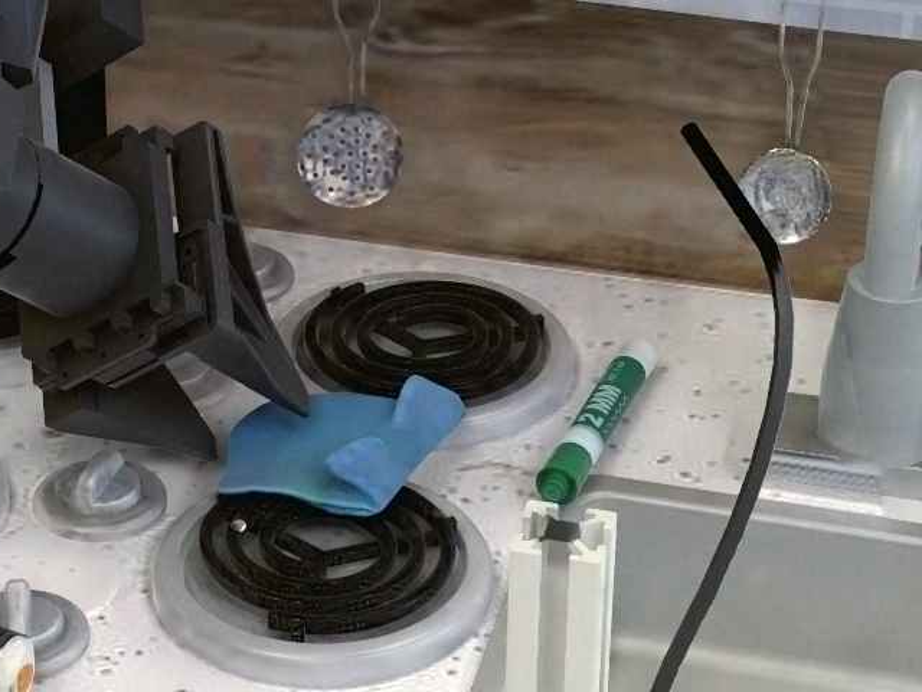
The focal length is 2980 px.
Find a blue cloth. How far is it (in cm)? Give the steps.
Position in the image: (345, 447)
Opposite edges: (223, 476), (446, 436)
Apparent size = sqrt((446 - 223)^2 + (476 - 436)^2) = 227 px
Actual size: about 9.5 cm
Distance from the camera = focal length * actual size / apparent size = 2980 * 9.5 / 227 = 124.7 cm
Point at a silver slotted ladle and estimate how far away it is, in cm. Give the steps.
Position in the image: (321, 131)
Opposite edges: (350, 36), (350, 207)
Apparent size = 207 - 36 = 171 px
Actual size: about 7.9 cm
Distance from the camera = focal length * actual size / apparent size = 2980 * 7.9 / 171 = 137.7 cm
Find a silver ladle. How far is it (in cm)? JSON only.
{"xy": [798, 180], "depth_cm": 128.6}
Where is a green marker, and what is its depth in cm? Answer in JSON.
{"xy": [610, 407], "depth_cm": 124.7}
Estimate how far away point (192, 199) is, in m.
1.181
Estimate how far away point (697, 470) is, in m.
1.238
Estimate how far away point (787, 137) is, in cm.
128.3
